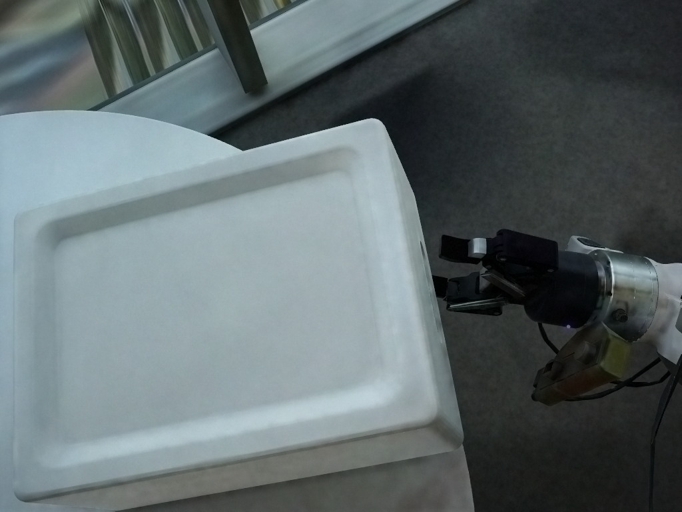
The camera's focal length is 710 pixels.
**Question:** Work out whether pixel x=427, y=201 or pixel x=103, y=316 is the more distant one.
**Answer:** pixel x=427, y=201

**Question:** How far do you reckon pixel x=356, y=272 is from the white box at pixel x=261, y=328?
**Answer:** 9.1 cm

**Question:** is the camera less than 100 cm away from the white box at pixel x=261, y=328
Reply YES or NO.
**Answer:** YES

